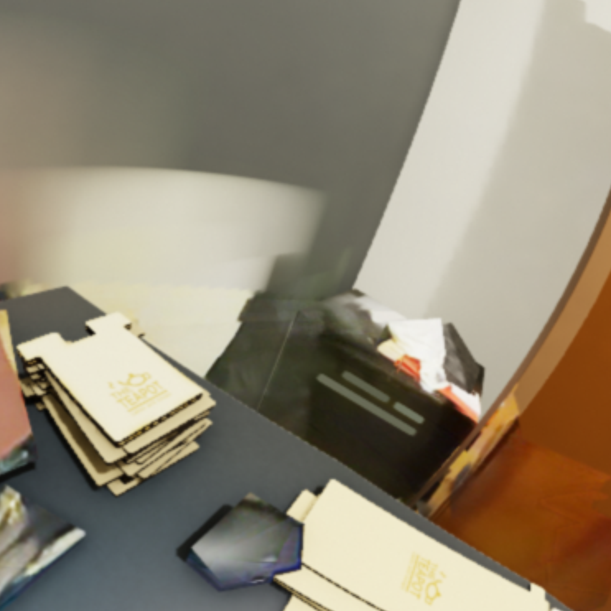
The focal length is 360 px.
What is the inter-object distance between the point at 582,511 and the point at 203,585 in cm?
101.3

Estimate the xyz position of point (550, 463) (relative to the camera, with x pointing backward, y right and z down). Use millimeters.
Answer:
(-679, 611, 355)

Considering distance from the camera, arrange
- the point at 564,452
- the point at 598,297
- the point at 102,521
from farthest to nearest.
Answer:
the point at 564,452 > the point at 598,297 > the point at 102,521

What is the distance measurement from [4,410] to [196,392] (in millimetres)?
128

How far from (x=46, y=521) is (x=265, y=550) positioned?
12.0 cm

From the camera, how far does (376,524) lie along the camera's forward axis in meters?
0.207

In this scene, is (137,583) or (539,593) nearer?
(137,583)

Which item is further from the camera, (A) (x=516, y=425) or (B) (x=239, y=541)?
(A) (x=516, y=425)

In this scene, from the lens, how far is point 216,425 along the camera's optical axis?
0.257 meters

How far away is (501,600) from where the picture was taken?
169 millimetres

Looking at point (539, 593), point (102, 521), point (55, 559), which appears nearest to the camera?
point (55, 559)

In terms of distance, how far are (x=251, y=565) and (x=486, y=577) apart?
0.177 metres

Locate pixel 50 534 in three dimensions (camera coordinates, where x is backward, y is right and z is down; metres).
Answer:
(-0.122, -0.127, 0.114)

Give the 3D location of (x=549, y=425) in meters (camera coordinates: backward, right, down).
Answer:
(-0.672, 0.572, 0.254)

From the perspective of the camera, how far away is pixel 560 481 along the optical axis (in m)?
0.671

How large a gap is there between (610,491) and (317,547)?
94.7cm

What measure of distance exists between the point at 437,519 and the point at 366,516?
84.5 centimetres

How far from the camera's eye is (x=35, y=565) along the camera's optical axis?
0.105 metres

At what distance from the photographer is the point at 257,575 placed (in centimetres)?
15.0

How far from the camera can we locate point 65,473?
167mm

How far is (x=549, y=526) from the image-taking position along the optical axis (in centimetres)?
69.4

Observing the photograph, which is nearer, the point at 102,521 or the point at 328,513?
the point at 102,521

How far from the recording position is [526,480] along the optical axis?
71.3 centimetres
